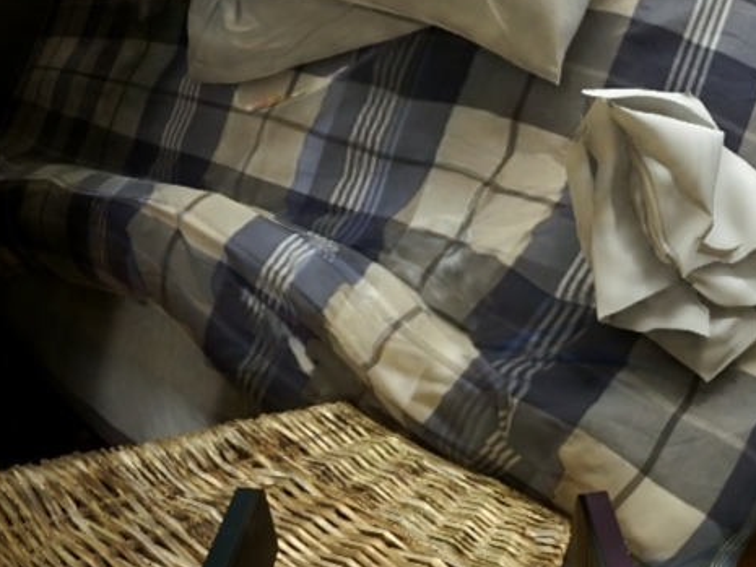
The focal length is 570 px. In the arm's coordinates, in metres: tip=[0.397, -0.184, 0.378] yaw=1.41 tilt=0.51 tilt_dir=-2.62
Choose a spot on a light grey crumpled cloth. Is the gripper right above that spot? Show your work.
Light grey crumpled cloth: at (665, 239)
Going straight down, the gripper lands at: (592, 350)
Gap right in the picture ≈ 0.070 m
Gap up in the picture ≈ 0.105 m
Picture right, in the arm's axes = (cos(yaw), sin(yaw)) = (cos(1.41), sin(1.41)) = (0.160, 0.987)
Picture up, in the arm's axes = (-sin(yaw), cos(yaw)) = (-0.987, 0.160)
Move = gap right · picture right + gap up · picture up = 0.070 · (0.160, 0.987) + 0.105 · (-0.987, 0.160) = (-0.092, 0.086) m
Target = tip + move = (0.397, -0.184) + (-0.092, 0.086) = (0.305, -0.098) m
Distance to move = √((-0.092)² + 0.086²) = 0.126 m
Lined up (within 0.02 m)? 0.126 ≥ 0.02, so no
